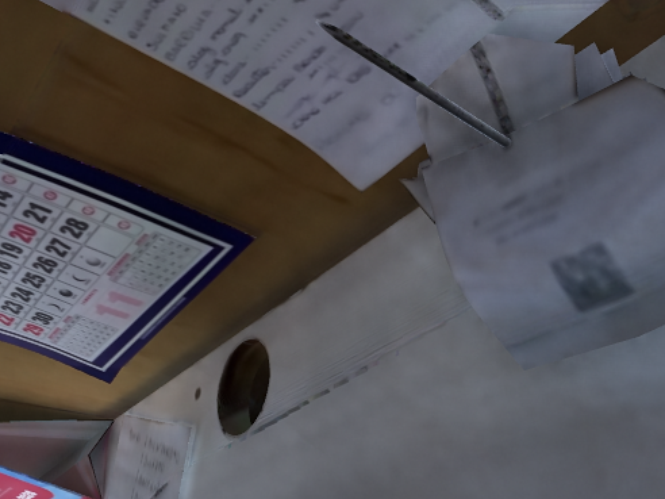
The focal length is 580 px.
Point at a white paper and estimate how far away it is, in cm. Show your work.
Position in the image: (599, 189)
Endpoints: (425, 213), (656, 85)
Size in the image = √((656 − 425)² + (213 − 85)²) = 264 px
Real size ≈ 7.4 cm
Distance from the camera = focal length × real size / size in the image = 580 × 7.4 / 264 = 16.3 cm
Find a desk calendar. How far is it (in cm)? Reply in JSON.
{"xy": [31, 487], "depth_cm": 45.4}
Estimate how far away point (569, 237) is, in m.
0.155
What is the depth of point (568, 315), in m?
0.160
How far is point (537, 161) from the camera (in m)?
0.170
